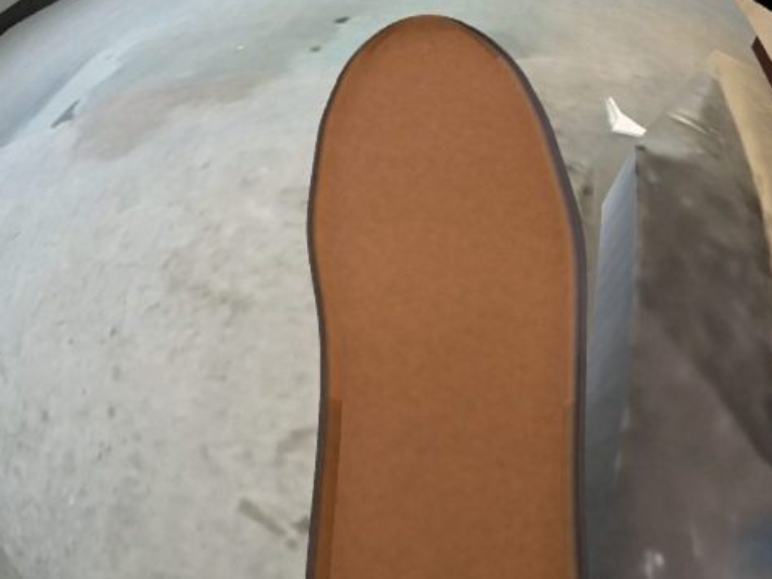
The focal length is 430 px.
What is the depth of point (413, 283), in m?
0.110
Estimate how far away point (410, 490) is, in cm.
8.8
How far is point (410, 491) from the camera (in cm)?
8.8
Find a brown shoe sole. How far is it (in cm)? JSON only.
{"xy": [441, 548], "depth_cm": 8.3}
